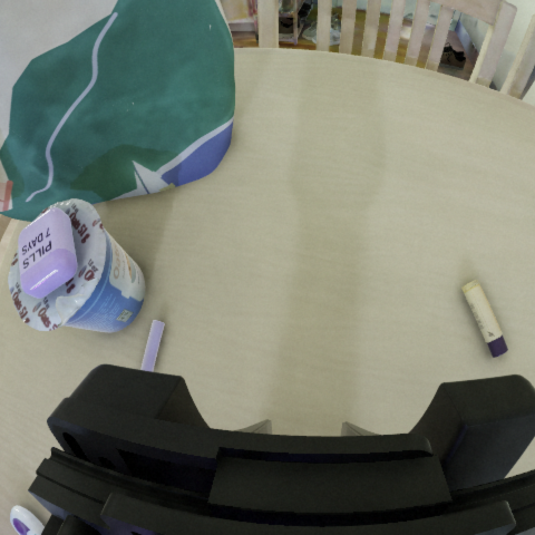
Sideways adjustment for the small cream tube in m? Reply in plain English. The lateral shift required before the jaws line up with the small cream tube is 0.144 metres to the right.
How long is a straight line from the fingertips to the thin pen in m? Reply in plain English. The straight-line distance between the gripper tips and the thin pen is 0.146 metres.
Before grasping the spot at pixel (483, 253), does the gripper need to go left? True or false? false
How far sideways must you move the gripper to be aligned with the spot at pixel (188, 293) in m? Reply in plain English. The side-to-side move that centers the gripper on the spot at pixel (188, 293) is 0.099 metres to the left.
Quick check: fingertips to the small cream tube, along the approach axis, how far in m? Reply in plain English. The approach depth from the fingertips to the small cream tube is about 0.094 metres.
Figure out whether the spot at pixel (387, 359) lies left or right of the hand. Reply in plain English. For alignment with the spot at pixel (387, 359), the direction of travel is right.
